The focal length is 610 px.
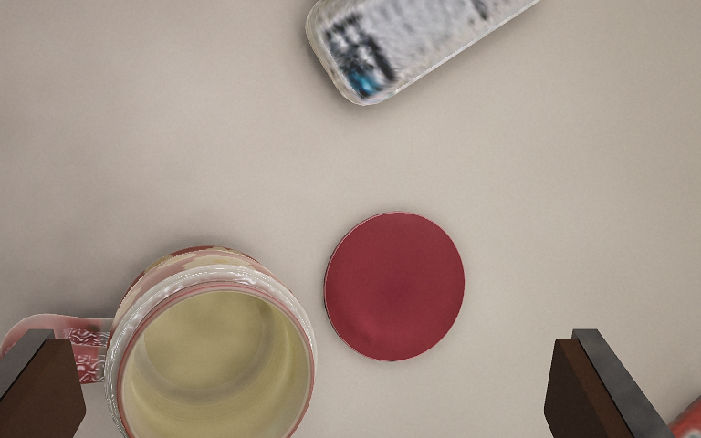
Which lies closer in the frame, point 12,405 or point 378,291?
point 12,405

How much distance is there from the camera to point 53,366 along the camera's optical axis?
8.9 cm

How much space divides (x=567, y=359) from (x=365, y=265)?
27.3 cm

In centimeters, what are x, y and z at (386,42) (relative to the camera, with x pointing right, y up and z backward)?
(2.0, 9.6, -33.3)

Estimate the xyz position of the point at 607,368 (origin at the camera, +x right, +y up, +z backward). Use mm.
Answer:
(36, -21, -86)

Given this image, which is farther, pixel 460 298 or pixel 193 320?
pixel 460 298

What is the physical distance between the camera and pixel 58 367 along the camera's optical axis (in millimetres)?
90

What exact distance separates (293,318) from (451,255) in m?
0.149

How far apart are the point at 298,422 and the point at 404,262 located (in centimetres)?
13.5

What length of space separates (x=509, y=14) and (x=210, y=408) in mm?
277

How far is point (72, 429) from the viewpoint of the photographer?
95 mm

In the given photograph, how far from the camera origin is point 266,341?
0.342 metres

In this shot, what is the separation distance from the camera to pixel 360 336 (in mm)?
363

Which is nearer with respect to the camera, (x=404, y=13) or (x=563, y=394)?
(x=563, y=394)

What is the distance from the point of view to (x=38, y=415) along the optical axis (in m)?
0.084

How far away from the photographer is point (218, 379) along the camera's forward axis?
336 mm

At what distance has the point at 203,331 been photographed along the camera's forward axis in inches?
13.05
